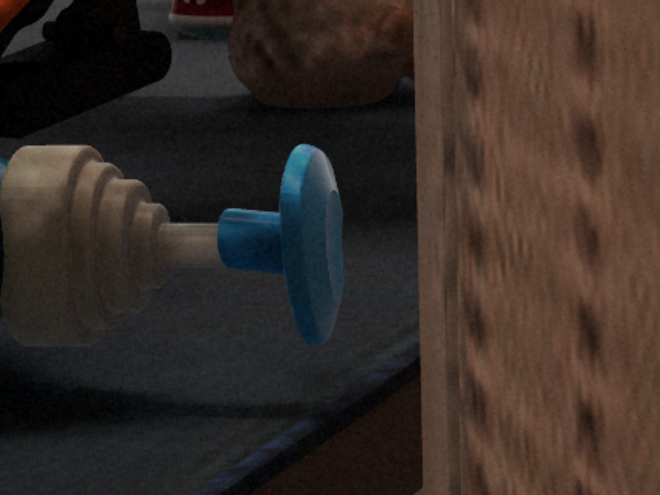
Seen from the camera, the point at <397, 17> lies at a depth of 98.7 centimeters.
The distance of the point at <77, 337> from the point at <192, 17> is about 61.9 centimeters.
The camera's distance to the point at <190, 23> comes out to 120.6 centimeters.
